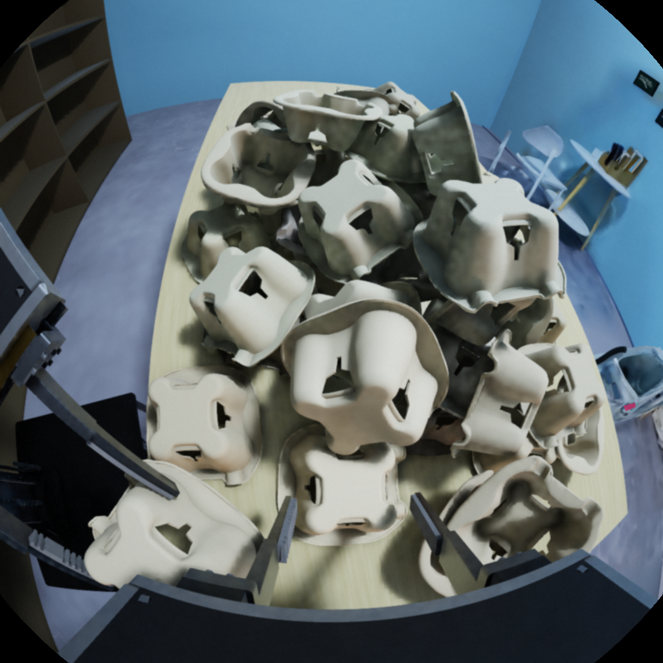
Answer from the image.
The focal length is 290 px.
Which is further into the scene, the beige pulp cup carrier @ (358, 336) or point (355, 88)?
point (355, 88)
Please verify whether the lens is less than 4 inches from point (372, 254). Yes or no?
no
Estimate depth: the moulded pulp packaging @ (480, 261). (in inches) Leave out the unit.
6
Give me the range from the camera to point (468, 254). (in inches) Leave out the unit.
6
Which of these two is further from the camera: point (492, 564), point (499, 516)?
point (499, 516)
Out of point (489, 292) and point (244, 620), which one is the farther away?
point (489, 292)
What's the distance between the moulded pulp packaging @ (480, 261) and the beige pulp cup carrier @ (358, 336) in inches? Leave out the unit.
3
